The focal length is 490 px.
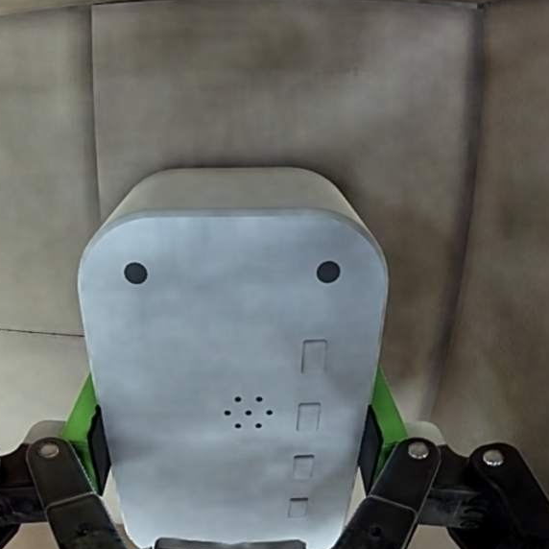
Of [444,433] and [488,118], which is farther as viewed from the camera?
[444,433]

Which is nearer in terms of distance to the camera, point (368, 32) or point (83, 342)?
point (368, 32)

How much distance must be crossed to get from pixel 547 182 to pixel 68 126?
146 millimetres

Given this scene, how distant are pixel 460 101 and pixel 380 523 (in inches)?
4.96

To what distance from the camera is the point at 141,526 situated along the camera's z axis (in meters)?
0.15

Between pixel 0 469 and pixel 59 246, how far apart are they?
86 millimetres

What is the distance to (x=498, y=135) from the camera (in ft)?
0.45

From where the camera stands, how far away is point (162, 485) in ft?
0.46

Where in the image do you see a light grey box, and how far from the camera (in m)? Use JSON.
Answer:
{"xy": [195, 325], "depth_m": 0.115}

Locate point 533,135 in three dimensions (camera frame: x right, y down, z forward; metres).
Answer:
(0.072, -0.035, 0.118)

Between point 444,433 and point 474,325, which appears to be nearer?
point 474,325

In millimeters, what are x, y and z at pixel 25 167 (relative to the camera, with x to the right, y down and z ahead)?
(-85, -35, 149)

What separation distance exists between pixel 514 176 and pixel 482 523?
0.10 meters

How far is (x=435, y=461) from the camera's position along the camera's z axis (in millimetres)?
107

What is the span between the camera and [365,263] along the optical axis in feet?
0.37

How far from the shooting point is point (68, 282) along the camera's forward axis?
168 millimetres

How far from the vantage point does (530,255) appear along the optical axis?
0.411 ft

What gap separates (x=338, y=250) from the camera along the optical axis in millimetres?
110
